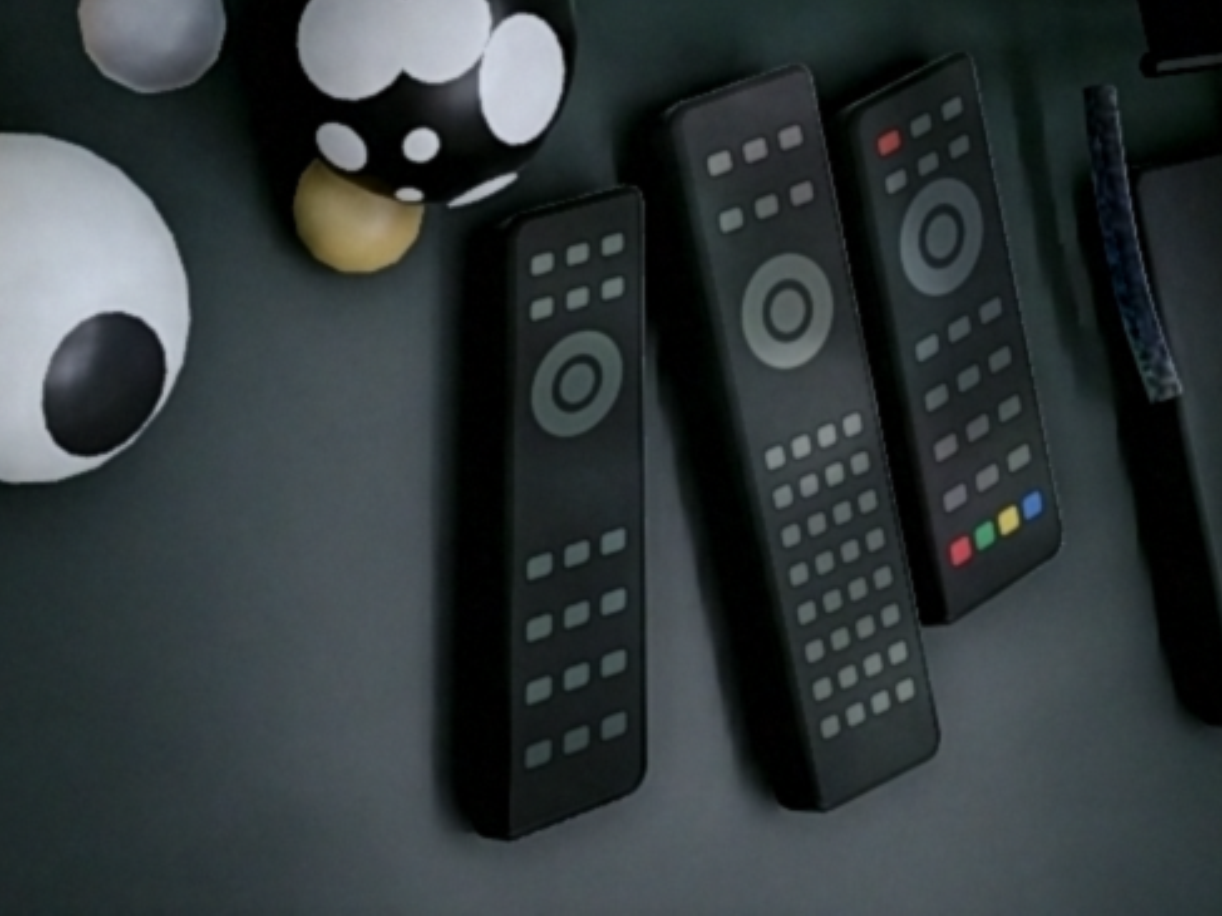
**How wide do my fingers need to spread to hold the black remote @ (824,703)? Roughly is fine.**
My estimate is 5cm.

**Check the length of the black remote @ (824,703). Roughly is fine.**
About 19cm, I think.

